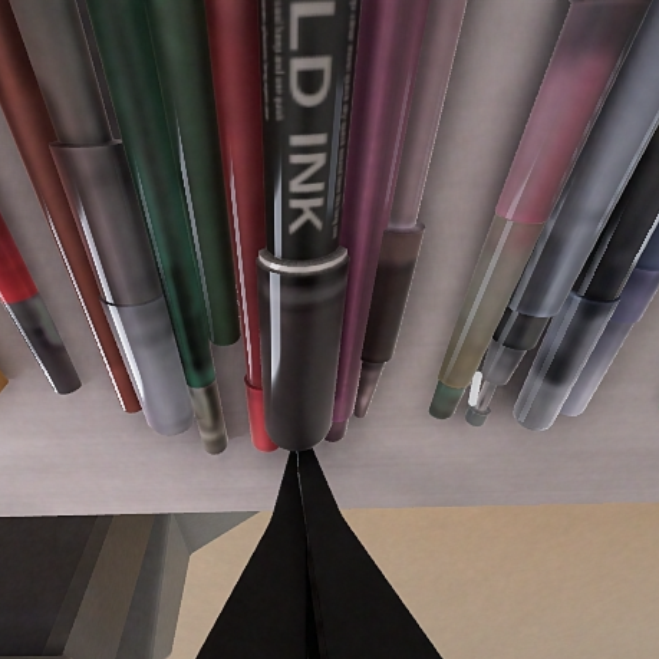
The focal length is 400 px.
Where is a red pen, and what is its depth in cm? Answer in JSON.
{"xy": [246, 111], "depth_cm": 6.5}
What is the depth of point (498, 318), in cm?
9.0
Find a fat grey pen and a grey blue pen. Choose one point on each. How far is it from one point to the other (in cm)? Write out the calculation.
Fat grey pen: pixel (59, 63), depth ≈ 6.1 cm
Grey blue pen: pixel (645, 101), depth ≈ 6.1 cm
Difference across the image ≈ 9.1 cm
Depth difference = 6.1 - 6.1 = 0.0 cm
Straight-line distance = sqrt(difference across the image^2 + depth difference^2) = sqrt(9.1^2 + 0.0^2) = 9.1 cm
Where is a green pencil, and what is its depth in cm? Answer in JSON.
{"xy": [198, 145], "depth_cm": 6.8}
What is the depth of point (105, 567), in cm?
36.2
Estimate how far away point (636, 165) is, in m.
0.070
